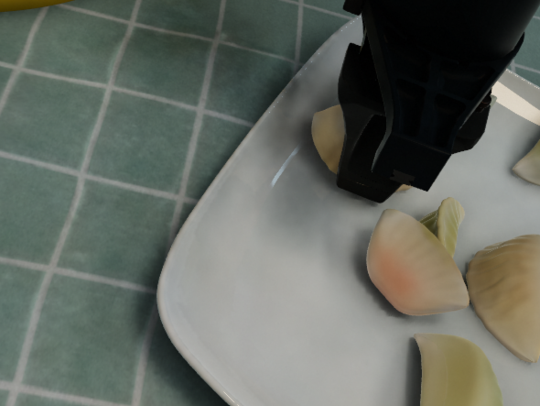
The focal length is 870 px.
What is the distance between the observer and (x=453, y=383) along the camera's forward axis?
296 millimetres

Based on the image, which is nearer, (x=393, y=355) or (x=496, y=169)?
(x=393, y=355)

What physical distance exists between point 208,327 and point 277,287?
0.131 feet

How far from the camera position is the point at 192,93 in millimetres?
384

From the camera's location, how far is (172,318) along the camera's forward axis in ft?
0.942

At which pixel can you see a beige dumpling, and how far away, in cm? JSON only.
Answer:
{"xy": [495, 291], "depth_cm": 34.1}

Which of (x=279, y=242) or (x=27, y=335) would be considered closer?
(x=27, y=335)

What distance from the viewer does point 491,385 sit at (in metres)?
0.291

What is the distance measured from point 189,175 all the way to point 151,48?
0.073 metres

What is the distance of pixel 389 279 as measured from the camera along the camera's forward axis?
0.327m

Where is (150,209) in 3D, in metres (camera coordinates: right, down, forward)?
(-0.047, 0.003, 0.346)

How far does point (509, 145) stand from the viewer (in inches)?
16.35

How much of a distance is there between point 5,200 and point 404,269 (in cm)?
15.2

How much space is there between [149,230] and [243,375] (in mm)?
74

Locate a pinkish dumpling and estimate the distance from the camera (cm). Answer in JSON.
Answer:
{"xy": [405, 273], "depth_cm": 32.5}

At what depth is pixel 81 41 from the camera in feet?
1.284

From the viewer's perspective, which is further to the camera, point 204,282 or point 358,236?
point 358,236

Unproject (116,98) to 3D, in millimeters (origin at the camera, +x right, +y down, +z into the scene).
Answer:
(-65, -44, 372)

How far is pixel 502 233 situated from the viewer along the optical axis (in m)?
0.378
